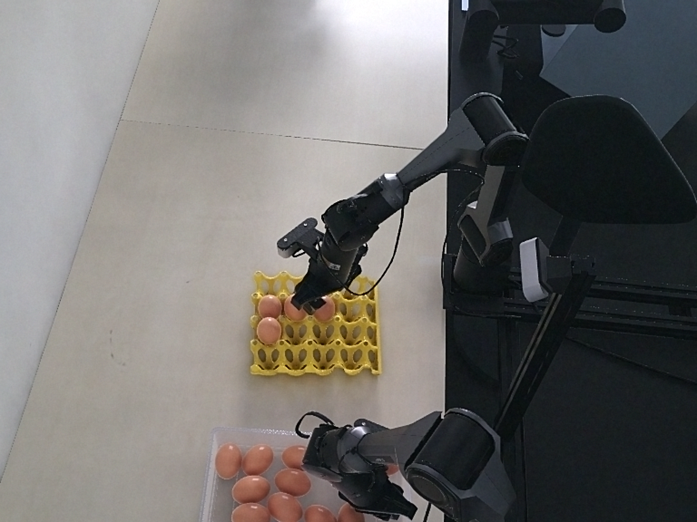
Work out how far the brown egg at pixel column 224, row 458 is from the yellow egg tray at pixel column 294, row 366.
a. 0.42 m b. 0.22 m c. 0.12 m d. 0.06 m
b
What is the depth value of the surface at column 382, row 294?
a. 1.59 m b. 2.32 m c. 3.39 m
a
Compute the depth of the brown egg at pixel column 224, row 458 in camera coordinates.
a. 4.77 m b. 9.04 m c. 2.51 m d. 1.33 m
d
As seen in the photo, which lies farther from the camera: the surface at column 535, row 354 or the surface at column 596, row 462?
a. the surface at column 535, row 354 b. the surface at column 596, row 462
b
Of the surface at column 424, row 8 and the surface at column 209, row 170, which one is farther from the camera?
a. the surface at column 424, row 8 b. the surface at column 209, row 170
a
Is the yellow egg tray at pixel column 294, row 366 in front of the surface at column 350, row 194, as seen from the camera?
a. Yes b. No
a
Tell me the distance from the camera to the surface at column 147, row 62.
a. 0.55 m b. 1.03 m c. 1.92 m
c
